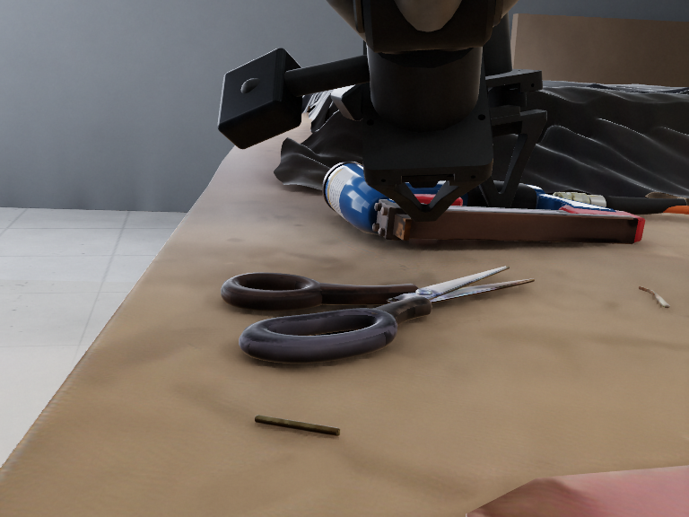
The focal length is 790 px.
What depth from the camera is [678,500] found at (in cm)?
22.5

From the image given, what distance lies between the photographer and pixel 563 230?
55.2cm

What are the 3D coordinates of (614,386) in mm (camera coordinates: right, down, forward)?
(108, 51, 317)

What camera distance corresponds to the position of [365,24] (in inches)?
12.10

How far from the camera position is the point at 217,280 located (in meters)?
0.438

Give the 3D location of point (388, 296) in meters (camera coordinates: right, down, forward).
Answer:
(0.022, 0.019, 0.400)

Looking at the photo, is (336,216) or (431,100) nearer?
(431,100)

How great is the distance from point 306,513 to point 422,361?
0.126 meters

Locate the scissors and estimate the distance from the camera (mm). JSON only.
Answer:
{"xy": [285, 341], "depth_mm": 322}

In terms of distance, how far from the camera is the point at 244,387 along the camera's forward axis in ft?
0.985

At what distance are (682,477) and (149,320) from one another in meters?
0.236

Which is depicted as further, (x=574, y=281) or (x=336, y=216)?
(x=336, y=216)

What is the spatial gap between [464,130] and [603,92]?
1.769 ft

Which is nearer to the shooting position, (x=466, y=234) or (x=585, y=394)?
(x=585, y=394)

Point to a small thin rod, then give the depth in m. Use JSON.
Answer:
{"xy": [307, 427], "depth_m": 0.265}

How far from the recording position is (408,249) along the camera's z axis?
0.530m

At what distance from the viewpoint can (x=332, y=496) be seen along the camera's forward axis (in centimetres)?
22.8

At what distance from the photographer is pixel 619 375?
0.328m

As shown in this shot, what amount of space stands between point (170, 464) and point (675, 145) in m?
0.732
